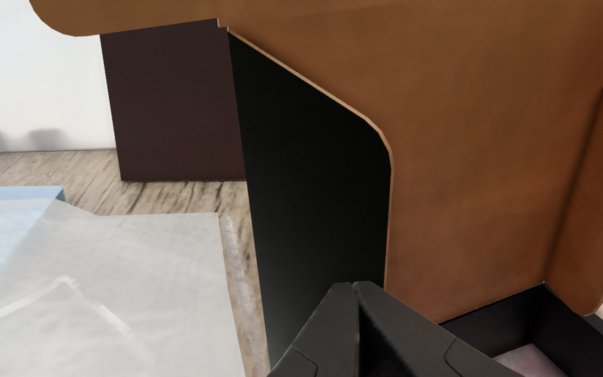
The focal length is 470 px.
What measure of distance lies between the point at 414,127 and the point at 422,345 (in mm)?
103

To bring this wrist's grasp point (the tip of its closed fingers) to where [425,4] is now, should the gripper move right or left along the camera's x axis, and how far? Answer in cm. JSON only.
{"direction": "right", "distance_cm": 2.6}

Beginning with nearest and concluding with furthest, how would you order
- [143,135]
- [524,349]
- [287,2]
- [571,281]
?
[287,2]
[571,281]
[524,349]
[143,135]

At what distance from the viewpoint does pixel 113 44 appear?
1.366 feet

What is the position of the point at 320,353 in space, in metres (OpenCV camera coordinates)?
(0.003, 0.025, 0.071)

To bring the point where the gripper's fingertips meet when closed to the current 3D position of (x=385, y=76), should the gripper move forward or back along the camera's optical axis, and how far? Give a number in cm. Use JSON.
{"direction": "forward", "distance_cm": 3.9}

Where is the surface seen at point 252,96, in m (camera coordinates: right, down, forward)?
(-0.013, -0.025, 0.127)

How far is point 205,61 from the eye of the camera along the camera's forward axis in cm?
41.6

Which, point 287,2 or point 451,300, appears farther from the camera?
point 451,300

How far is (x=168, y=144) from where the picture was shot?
440mm

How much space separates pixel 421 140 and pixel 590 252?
0.093 meters

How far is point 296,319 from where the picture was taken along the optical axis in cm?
16.4

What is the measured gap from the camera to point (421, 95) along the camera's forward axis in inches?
6.16

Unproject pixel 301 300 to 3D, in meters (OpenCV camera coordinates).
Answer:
(0.000, 0.037, 0.157)

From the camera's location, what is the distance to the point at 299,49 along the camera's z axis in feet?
0.434

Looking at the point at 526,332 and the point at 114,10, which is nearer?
the point at 114,10

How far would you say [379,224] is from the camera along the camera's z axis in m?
0.119

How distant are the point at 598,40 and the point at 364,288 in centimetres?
14.5

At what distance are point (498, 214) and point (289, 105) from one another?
0.126 metres

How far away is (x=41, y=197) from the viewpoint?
402 millimetres

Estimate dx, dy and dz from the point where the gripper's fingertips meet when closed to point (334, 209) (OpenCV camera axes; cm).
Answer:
(-0.2, -2.1, 1.8)

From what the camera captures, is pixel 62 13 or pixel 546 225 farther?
pixel 546 225

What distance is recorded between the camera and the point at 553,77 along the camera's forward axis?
0.176 m

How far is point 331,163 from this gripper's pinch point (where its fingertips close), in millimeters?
35

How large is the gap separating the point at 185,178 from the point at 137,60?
0.114 m

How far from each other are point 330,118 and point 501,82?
0.086 m

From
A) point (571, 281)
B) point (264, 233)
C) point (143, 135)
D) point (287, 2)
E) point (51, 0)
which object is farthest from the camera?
point (143, 135)
